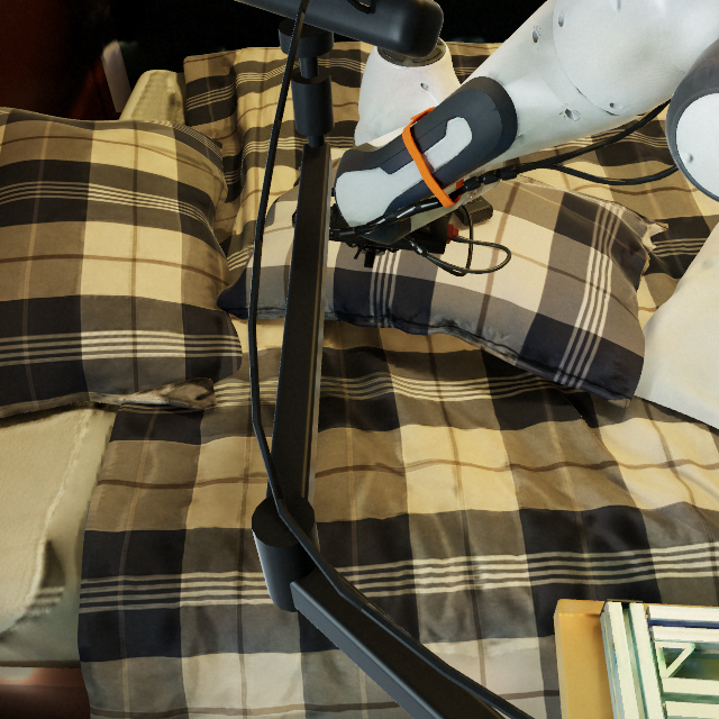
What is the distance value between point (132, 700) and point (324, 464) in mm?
381

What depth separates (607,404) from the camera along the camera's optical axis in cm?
116.8

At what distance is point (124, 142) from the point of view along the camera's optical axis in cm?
147.1

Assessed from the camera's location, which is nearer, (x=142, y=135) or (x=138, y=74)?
(x=142, y=135)

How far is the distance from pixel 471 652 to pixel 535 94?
2.225ft

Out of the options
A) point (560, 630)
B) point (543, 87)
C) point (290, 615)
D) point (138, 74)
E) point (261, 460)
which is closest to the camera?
point (543, 87)

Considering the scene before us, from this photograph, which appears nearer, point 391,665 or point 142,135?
point 391,665

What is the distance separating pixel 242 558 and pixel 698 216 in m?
1.011

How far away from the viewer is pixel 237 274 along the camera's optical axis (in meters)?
1.383

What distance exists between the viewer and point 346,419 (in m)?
1.162

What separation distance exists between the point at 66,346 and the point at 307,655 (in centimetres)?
56.5

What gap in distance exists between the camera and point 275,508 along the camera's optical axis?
0.330 metres

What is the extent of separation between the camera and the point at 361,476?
1.092 metres

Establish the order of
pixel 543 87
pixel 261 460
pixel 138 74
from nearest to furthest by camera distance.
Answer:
pixel 543 87
pixel 261 460
pixel 138 74

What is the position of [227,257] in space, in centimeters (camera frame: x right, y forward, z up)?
(-23.4, 143.2, 18.0)

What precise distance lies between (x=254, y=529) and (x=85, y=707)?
989mm

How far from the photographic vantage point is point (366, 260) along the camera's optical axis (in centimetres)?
108.1

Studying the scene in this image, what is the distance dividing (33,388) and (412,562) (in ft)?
2.016

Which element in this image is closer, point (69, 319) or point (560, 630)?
point (560, 630)

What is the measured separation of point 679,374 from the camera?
1.154 meters

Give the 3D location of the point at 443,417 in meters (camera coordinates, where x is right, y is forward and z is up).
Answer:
(0.121, 1.172, -0.084)

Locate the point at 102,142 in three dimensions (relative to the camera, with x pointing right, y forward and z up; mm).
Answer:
(-461, 1450, 390)

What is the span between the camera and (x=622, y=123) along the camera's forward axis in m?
0.607
